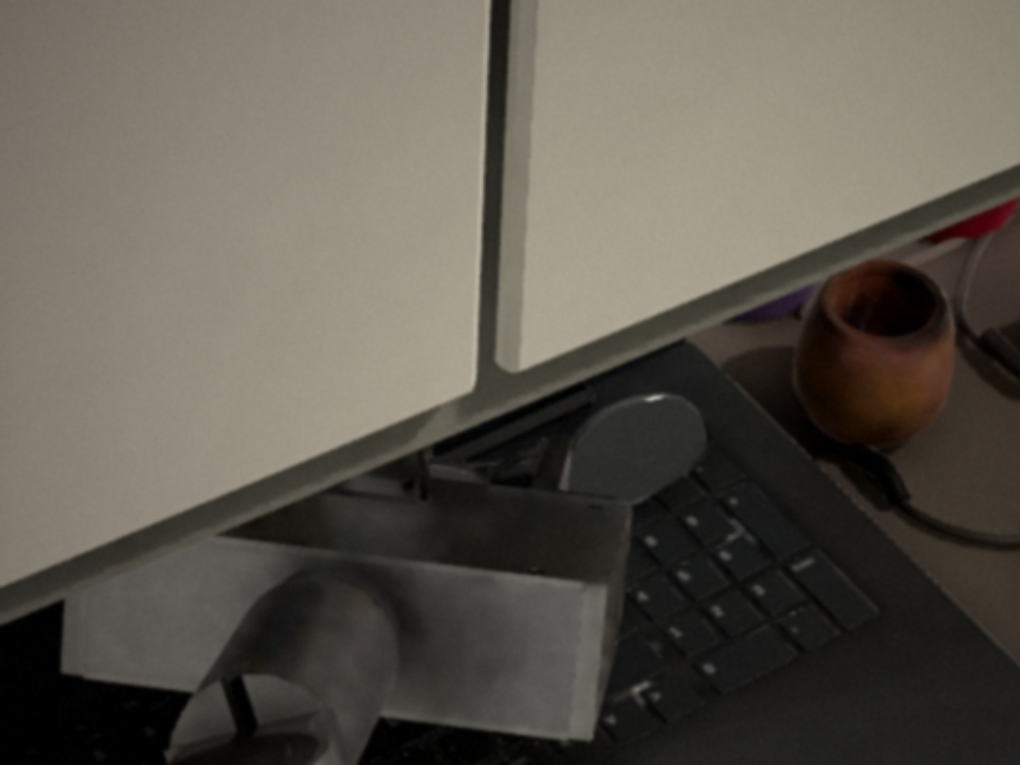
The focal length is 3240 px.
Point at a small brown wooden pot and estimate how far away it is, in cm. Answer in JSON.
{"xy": [860, 323], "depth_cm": 115.2}
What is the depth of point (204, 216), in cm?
49.3
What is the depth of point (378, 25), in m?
0.488
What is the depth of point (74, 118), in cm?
46.5
